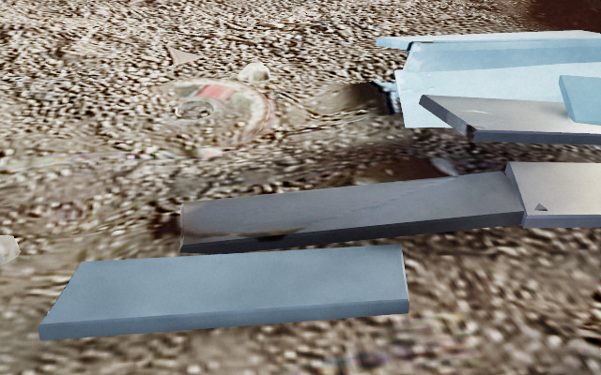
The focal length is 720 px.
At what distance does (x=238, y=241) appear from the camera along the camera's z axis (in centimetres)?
19.6

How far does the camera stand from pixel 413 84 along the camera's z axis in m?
0.295

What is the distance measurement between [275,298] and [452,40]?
173 millimetres

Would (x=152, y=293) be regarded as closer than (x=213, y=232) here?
Yes

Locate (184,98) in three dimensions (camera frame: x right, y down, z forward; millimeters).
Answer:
(-49, -38, 308)

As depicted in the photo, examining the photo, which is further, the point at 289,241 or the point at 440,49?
the point at 440,49

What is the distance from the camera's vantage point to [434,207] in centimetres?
21.0

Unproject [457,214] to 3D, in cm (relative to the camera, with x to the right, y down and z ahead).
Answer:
(4.5, 0.8, 20.5)

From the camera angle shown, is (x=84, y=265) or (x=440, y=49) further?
(x=440, y=49)

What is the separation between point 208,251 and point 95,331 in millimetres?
43

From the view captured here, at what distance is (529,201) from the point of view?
210mm

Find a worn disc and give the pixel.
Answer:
(229,125)

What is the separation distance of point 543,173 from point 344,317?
0.092 metres

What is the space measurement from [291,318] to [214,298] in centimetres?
1.9

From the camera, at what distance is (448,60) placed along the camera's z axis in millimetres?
305

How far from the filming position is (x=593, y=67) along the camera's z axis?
0.316 metres

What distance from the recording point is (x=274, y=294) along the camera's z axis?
175 millimetres

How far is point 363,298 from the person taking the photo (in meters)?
0.176
